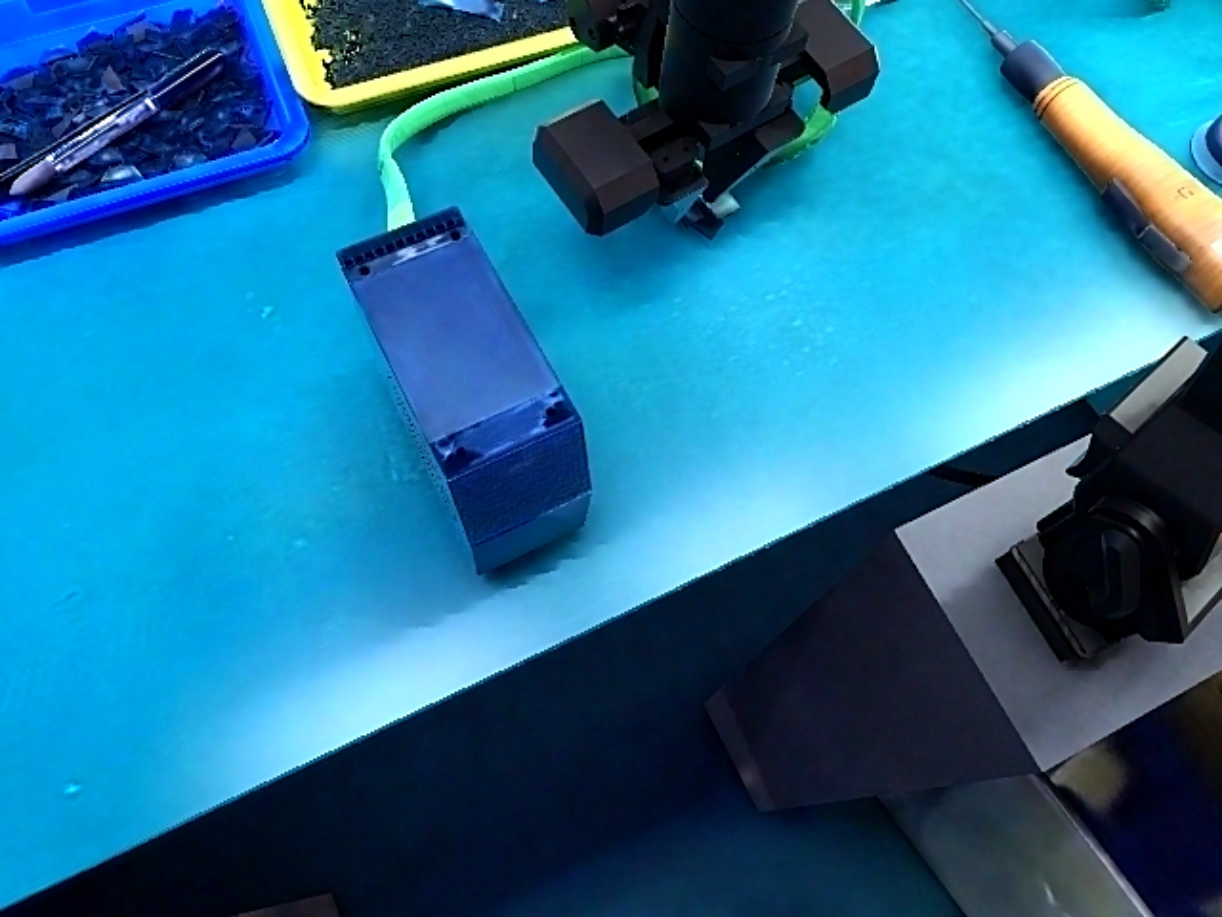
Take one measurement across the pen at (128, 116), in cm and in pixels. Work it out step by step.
Real span ~ 14.7 cm
Endpoints: (12, 194), (223, 54)
Span in the image = sqrt((223 - 12)**2 + (194 - 54)**2) = 253 px
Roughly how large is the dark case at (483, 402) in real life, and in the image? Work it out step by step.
Real span ~ 16.5 cm
Endpoints: (399, 227), (549, 540)
Span in the image = sqrt((549 - 399)**2 + (540 - 227)**2) = 347 px
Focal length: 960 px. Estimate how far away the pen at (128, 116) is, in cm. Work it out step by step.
Distance = focal length * real span / span in the image = 960 * 14.7 / 253 = 55.8 cm
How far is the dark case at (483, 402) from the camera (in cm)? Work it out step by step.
Distance = focal length * real span / span in the image = 960 * 16.5 / 347 = 45.6 cm
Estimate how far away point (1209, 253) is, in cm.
56.0
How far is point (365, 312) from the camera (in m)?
0.43
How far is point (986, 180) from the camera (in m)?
0.61
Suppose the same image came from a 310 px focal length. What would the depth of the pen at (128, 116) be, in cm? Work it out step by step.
Distance = focal length * real span / span in the image = 310 * 14.7 / 253 = 18.0 cm
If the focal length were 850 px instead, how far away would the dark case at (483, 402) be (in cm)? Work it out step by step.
Distance = focal length * real span / span in the image = 850 * 16.5 / 347 = 40.4 cm
